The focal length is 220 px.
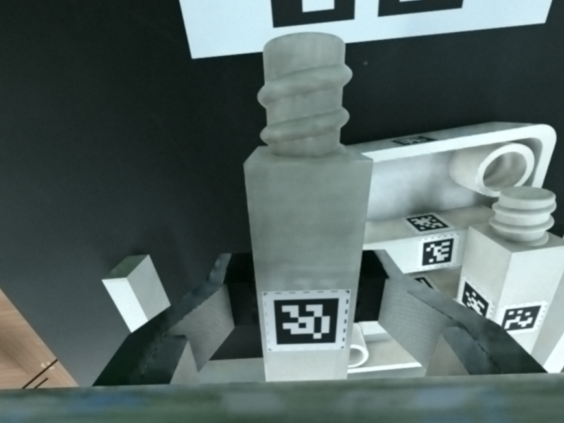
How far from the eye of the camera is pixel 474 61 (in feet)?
0.429

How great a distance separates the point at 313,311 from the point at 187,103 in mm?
148

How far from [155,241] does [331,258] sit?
18.1 centimetres

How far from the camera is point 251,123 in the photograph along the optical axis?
0.150 meters

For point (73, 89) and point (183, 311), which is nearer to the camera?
point (183, 311)

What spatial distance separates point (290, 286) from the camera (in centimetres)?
6.4

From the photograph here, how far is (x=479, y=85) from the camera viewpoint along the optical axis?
0.136m

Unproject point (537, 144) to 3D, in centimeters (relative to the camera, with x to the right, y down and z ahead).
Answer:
(15.0, -3.9, 12.4)

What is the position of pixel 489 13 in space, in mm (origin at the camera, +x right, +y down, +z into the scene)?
(120, -114, 121)

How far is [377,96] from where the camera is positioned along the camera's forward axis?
14.1 centimetres

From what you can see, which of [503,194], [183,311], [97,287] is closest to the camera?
[183,311]

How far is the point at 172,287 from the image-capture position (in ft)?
0.702

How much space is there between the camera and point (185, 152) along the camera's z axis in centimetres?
16.0

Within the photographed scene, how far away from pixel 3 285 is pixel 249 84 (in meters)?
0.298

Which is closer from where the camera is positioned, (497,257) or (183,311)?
(183,311)

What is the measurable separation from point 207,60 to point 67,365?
14.49 inches

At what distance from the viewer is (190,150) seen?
0.159 m

